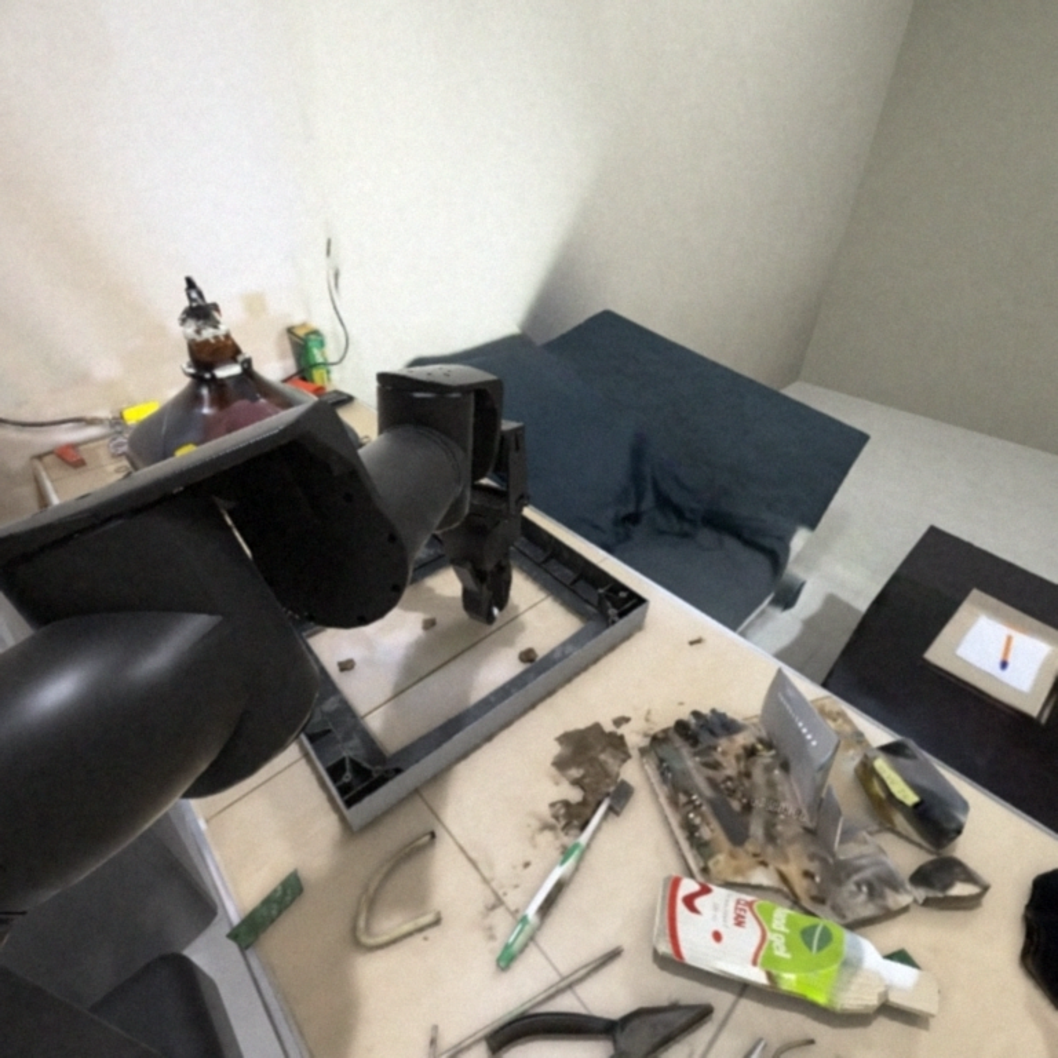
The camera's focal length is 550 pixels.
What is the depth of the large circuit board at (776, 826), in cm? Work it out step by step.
Real span ≈ 24.1 cm
Edge pixels: (686, 864), (931, 762)
Apparent span = √((931 − 686)² + (864 − 762)²) = 265 px
Depth = focal length × real span / apparent span = 550 × 24.1 / 265 = 50.0 cm
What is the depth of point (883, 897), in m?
0.437
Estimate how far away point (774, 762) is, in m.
0.516
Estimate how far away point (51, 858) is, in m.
0.158
